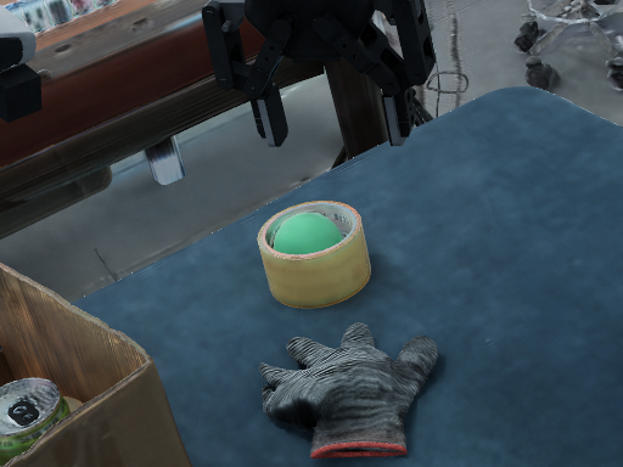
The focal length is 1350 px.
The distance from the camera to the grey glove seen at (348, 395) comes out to 39.0 inches.
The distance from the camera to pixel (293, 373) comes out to 40.7 inches.
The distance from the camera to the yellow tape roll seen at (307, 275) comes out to 44.3 inches.
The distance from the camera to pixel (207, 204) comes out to 111.0 inches.
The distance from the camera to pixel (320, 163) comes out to 113.2 inches.
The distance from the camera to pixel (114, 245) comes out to 108.5 inches.
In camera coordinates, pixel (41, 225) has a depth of 113.4 inches.
